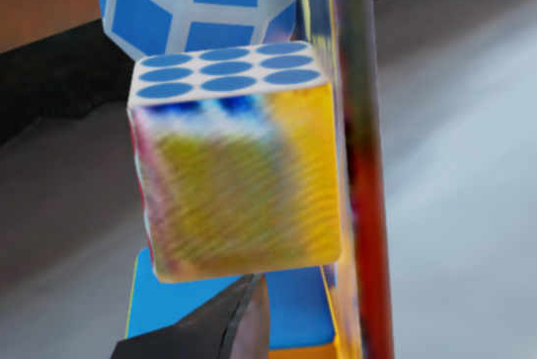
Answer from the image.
(1) What forward distance along the gripper's axis separates the fingertips from the spot at (351,206)?
Solution: 0.007 m.
(2) The spot at (351,206) sideways from the fingers: how far?
Solution: Left: 0.010 m.
(3) Where does the spot at (351,206) lie vertically with respect to the gripper's line of approach, according to the wrist camera?
Solution: Up: 0.008 m.
